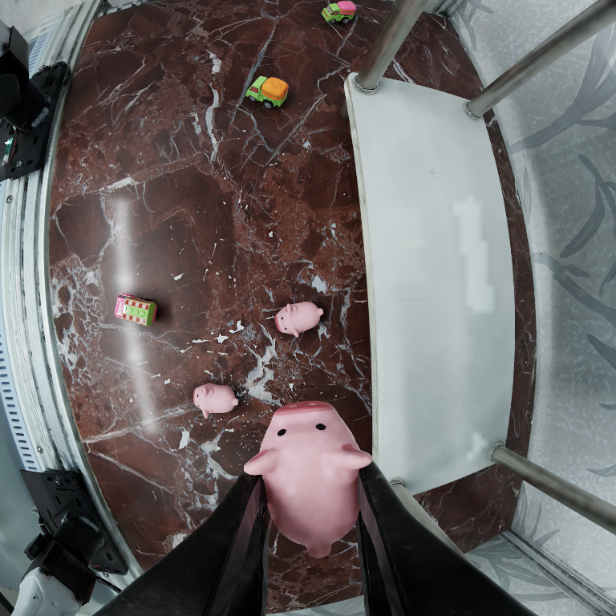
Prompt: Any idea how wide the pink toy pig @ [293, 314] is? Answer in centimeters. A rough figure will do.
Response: 3 centimeters

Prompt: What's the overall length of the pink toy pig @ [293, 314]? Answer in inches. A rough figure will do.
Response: 2 inches

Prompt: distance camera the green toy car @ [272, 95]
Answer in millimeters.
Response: 290 millimeters

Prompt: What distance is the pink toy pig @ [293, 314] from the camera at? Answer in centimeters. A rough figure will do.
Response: 30 centimeters

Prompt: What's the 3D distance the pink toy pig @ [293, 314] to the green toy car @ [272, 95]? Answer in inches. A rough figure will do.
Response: 10 inches

